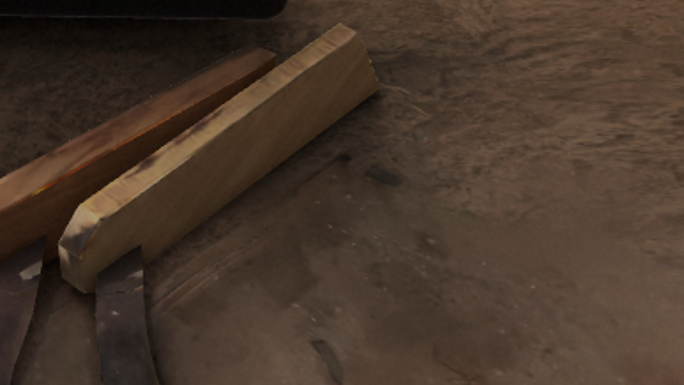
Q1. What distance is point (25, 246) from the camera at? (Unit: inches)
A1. 29.7

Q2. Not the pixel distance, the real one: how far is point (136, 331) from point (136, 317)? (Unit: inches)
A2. 0.5

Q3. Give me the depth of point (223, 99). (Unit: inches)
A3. 33.6

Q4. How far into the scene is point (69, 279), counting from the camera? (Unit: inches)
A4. 29.7

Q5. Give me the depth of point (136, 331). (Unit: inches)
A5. 29.2

